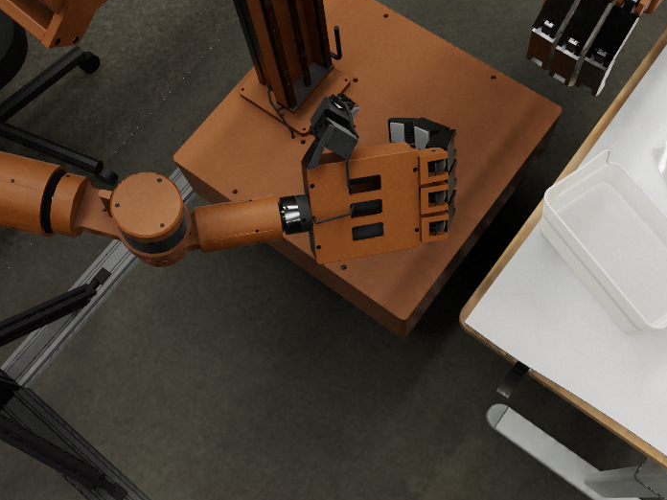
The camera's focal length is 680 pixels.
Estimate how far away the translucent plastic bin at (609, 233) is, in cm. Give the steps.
Actual size ≈ 14.7 cm
Edges: (582, 281), (665, 213)
Apparent size = √((665 - 582)² + (281 - 213)²) = 107 px
Distance from the camera = focal length · actual size / apparent size = 680 · 14.7 / 107 = 93.4 cm
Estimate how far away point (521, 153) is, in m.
1.41
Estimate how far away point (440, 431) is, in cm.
155.0
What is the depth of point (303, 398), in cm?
159.2
